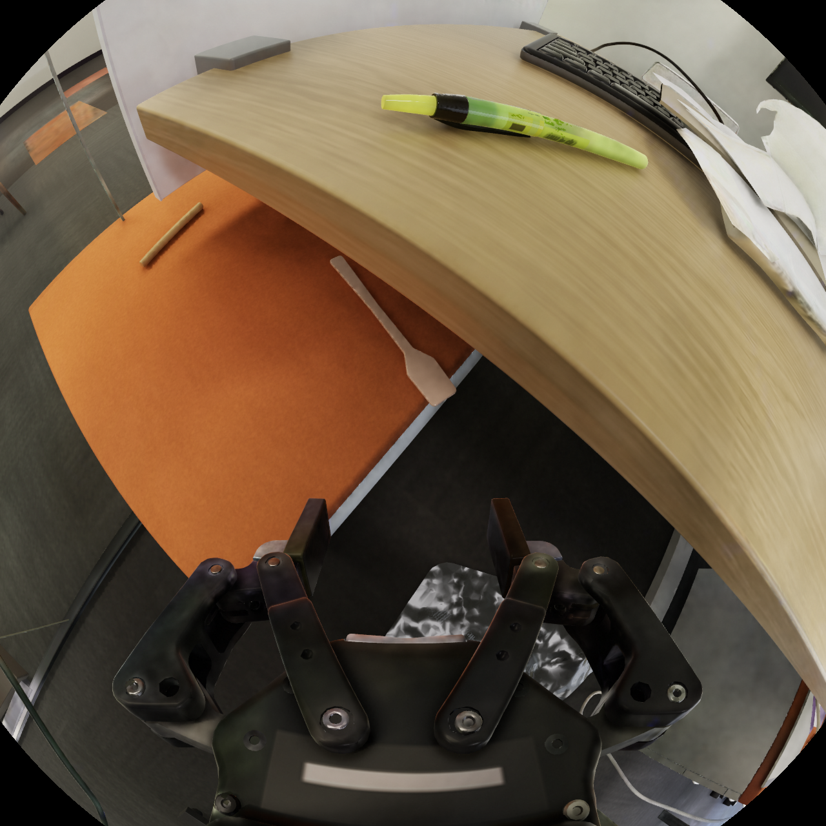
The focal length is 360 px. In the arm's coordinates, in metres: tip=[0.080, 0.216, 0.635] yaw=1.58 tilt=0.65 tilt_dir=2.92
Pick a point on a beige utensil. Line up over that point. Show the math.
Beige utensil: at (418, 372)
Going straight down, the gripper lands at: (364, 518)
Error right in the image ≈ 0.017 m
Error up in the image ≈ 0.097 m
Image right, in the arm's axes = (cos(yaw), sin(yaw)) = (cos(1.58), sin(1.58)) = (-0.009, 1.000)
Image up, in the arm's axes = (-sin(yaw), cos(yaw)) = (-1.000, -0.009)
Move = error right · image right + error up · image up = 0.017 · (-0.009, 1.000) + 0.097 · (-1.000, -0.009) = (-0.097, 0.016) m
Goal = tip + move = (0.080, 0.216) + (-0.097, 0.016) = (-0.017, 0.232) m
Distance to move = √((-0.097)² + 0.016²) = 0.098 m
Lined up before moving (within 0.02 m)? 0.098 ≥ 0.02, so no
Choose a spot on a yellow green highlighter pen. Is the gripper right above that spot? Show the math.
Yellow green highlighter pen: at (598, 148)
Going straight down, the gripper lands at: (364, 518)
Error right in the image ≈ 0.086 m
Error up in the image ≈ 0.165 m
Image right, in the arm's axes = (cos(yaw), sin(yaw)) = (cos(1.58), sin(1.58)) = (-0.009, 1.000)
Image up, in the arm's axes = (-sin(yaw), cos(yaw)) = (-1.000, -0.009)
Move = error right · image right + error up · image up = 0.086 · (-0.009, 1.000) + 0.165 · (-1.000, -0.009) = (-0.166, 0.085) m
Goal = tip + move = (0.080, 0.216) + (-0.166, 0.085) = (-0.086, 0.301) m
Distance to move = √((-0.166)² + 0.085²) = 0.186 m
Lined up (within 0.02 m)? 0.186 ≥ 0.02, so no
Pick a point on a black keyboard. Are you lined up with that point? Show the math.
Black keyboard: at (606, 80)
Going straight down, the gripper lands at: (364, 518)
Error right in the image ≈ 0.157 m
Error up in the image ≈ 0.324 m
Image right, in the arm's axes = (cos(yaw), sin(yaw)) = (cos(1.58), sin(1.58)) = (-0.009, 1.000)
Image up, in the arm's axes = (-sin(yaw), cos(yaw)) = (-1.000, -0.009)
Move = error right · image right + error up · image up = 0.157 · (-0.009, 1.000) + 0.324 · (-1.000, -0.009) = (-0.325, 0.154) m
Goal = tip + move = (0.080, 0.216) + (-0.325, 0.154) = (-0.245, 0.370) m
Distance to move = √((-0.325)² + 0.154²) = 0.360 m
Lined up (within 0.02 m)? 0.360 ≥ 0.02, so no
